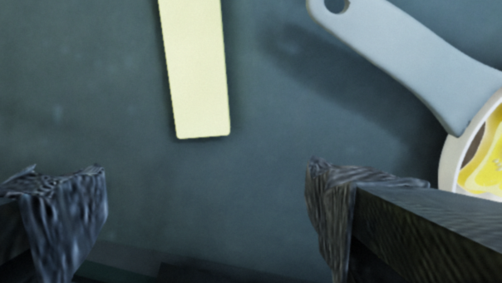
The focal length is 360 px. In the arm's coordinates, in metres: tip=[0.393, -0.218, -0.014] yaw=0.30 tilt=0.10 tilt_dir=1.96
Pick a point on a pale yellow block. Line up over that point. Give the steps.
Pale yellow block: at (193, 109)
Where the gripper would land: (222, 97)
Gap right in the image ≈ -0.013 m
Gap up in the image ≈ -0.005 m
Image right, in the arm's axes = (cos(yaw), sin(yaw)) = (cos(0.30), sin(0.30)) = (0.955, 0.296)
Image up, in the arm's axes = (-sin(yaw), cos(yaw)) = (-0.296, 0.955)
Move = gap right × image right + gap up × image up = -0.013 × (0.955, 0.296) + (-0.005) × (-0.296, 0.955) = (-0.011, -0.009) m
Target = tip + move = (0.393, -0.218) + (-0.011, -0.009) = (0.382, -0.227) m
Length of the move = √((-0.011)² + (-0.009)²) = 0.014 m
Lined up before moving (within 0.02 m)? 0.014 < 0.02, so yes
